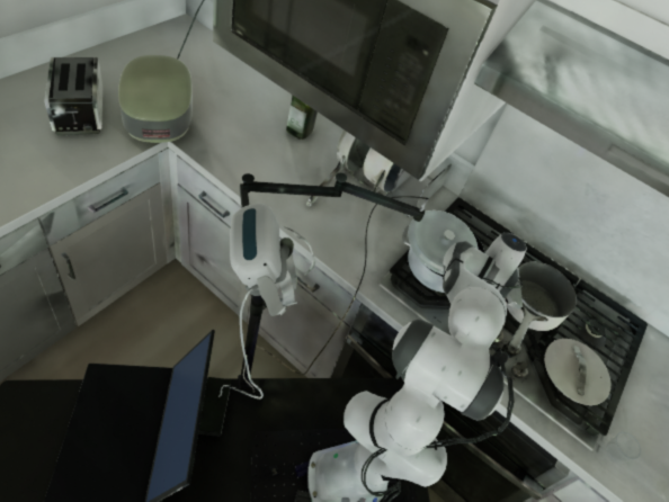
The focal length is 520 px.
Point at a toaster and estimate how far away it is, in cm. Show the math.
Position in the image: (83, 109)
Edges: (73, 57), (73, 134)
Span in the image = 134 - 57 = 77 px
Real span ≈ 29.4 cm
Depth = focal length × real span / span in the image = 520 × 29.4 / 77 = 198.5 cm
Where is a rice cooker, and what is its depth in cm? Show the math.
Position in the image: (160, 93)
Edges: (118, 99), (192, 99)
Span in the image = 192 - 118 = 74 px
Real span ≈ 24.8 cm
Depth = focal length × real span / span in the image = 520 × 24.8 / 74 = 174.3 cm
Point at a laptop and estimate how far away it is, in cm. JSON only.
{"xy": [137, 444], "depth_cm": 137.0}
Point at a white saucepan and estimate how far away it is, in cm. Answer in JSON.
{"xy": [553, 277], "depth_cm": 169.7}
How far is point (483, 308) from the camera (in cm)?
99.9
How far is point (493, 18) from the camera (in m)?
1.031
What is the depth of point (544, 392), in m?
1.541
